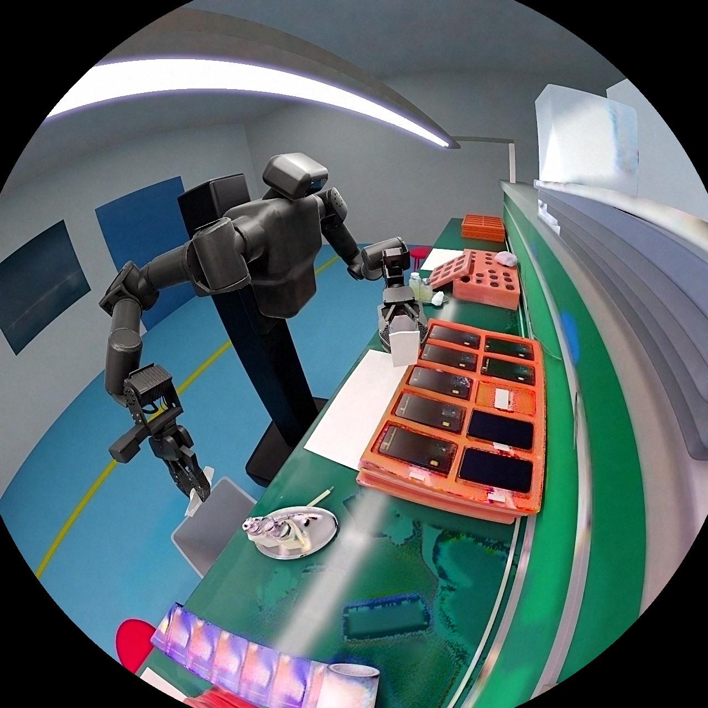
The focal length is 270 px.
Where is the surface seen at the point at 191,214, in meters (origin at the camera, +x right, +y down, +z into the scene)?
(-0.449, -0.385, 0.577)

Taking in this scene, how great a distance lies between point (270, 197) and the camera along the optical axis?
54.0 centimetres

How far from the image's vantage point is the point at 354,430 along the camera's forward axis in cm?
72.0

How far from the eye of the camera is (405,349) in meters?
0.57

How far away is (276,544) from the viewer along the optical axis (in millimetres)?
475

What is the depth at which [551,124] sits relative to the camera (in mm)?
286

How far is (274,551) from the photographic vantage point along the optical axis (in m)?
0.47

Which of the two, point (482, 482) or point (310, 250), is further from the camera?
point (310, 250)

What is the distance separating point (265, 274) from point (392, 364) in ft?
1.71

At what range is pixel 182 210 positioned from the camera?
573mm

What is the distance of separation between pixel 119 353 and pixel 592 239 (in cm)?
68.9

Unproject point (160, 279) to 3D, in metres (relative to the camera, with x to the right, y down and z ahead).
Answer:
(-0.439, -0.169, 0.481)

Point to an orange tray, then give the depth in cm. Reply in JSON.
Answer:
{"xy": [529, 396], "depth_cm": 59.2}

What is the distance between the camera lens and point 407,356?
1.969 ft

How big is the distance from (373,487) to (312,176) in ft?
2.30

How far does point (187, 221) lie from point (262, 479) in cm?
113.5

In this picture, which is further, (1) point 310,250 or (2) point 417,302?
(1) point 310,250

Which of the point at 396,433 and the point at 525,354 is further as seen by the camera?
the point at 525,354
